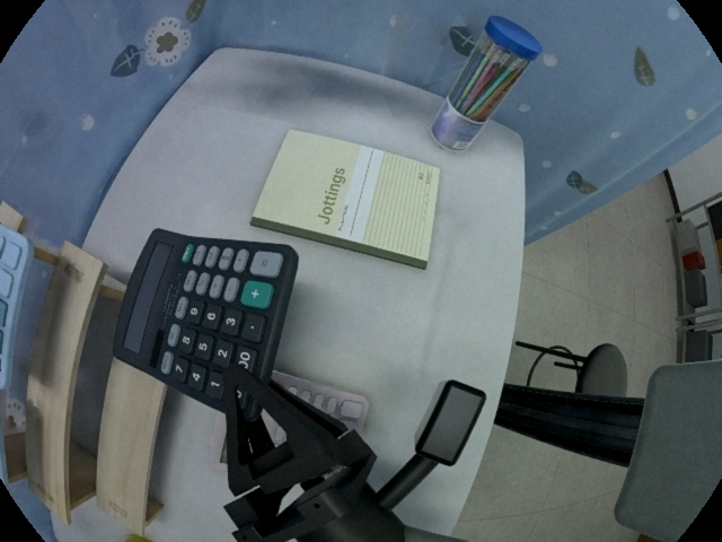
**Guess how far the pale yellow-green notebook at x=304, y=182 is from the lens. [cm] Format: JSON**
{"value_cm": 33.2}

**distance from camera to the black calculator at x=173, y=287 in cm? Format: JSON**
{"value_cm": 19.4}

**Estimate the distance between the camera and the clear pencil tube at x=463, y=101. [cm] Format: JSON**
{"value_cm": 29.5}

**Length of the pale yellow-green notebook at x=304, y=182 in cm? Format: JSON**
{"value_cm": 21.2}

